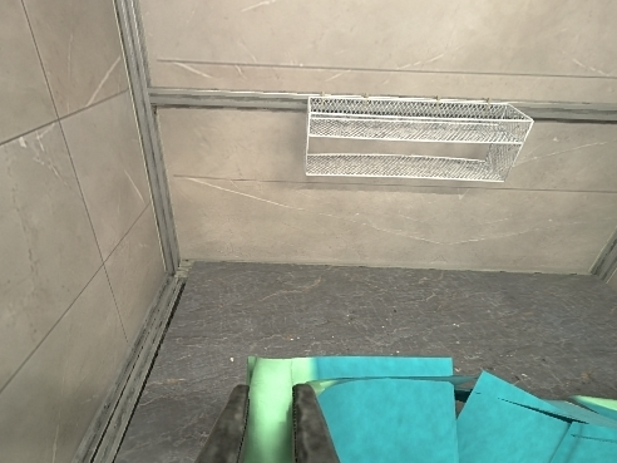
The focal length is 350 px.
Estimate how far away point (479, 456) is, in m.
0.164
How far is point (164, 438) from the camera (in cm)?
54.7
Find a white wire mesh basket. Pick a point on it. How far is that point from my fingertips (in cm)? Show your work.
Where the fingertips would meet: at (271, 399), depth ≈ 9.8 cm
White wire mesh basket: at (518, 141), depth ≈ 68.7 cm
Ahead = object depth − fingertip depth = 68.7 − 9.8 = 58.9 cm
Right of the fingertips ≈ 46.8 cm
Down from the fingertips ≈ -25.3 cm
Straight-line distance = √(ahead² + right² + down²) = √(58.9² + 46.8² + (-25.3)²) = 79.4 cm
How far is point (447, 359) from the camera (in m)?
0.161
